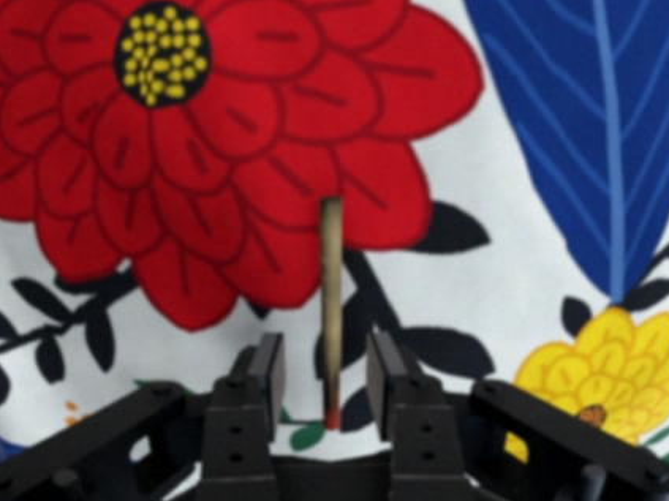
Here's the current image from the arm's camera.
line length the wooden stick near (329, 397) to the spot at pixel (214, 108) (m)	0.119
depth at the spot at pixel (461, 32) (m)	0.126
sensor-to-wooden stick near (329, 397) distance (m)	0.179
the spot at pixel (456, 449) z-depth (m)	0.073
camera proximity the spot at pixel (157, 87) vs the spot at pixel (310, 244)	spot at pixel (157, 87)
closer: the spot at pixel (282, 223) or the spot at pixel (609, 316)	spot at pixel (282, 223)
